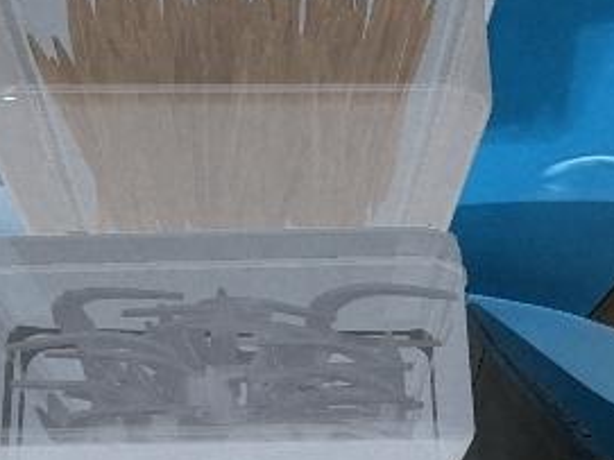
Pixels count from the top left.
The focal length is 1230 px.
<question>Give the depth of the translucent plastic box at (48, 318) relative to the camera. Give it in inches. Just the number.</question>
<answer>4.9</answer>
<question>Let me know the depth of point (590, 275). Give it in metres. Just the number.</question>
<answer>0.305</answer>
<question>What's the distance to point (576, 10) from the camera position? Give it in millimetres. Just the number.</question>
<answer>195</answer>
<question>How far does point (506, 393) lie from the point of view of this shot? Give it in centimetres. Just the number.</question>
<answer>11.9</answer>
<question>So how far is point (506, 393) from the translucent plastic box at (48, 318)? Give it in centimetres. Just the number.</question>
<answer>4.6</answer>
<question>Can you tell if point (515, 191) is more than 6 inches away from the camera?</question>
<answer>yes</answer>
